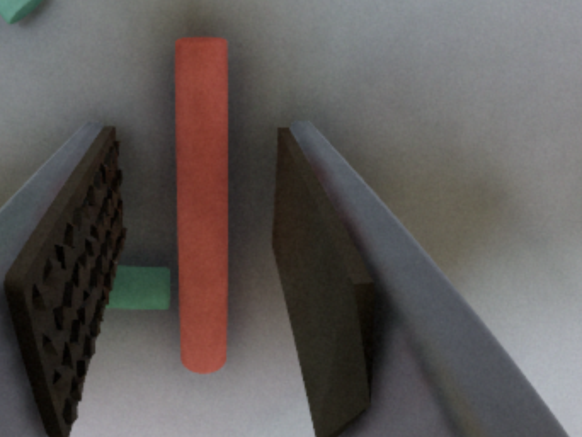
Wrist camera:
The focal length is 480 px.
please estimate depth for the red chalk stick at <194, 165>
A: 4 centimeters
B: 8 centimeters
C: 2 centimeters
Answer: B
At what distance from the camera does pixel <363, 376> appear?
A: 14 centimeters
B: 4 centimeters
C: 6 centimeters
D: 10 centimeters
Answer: B
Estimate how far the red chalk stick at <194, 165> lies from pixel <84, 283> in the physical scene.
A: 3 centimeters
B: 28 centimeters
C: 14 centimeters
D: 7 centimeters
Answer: A
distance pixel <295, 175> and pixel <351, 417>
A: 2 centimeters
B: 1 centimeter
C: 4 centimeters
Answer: C
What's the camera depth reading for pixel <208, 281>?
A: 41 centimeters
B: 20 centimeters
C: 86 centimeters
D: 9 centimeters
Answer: D
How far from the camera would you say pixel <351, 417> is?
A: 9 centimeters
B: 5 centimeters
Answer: B
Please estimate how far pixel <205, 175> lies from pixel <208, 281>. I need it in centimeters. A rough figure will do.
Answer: 2 centimeters
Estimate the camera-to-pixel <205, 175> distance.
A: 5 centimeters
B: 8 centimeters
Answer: B
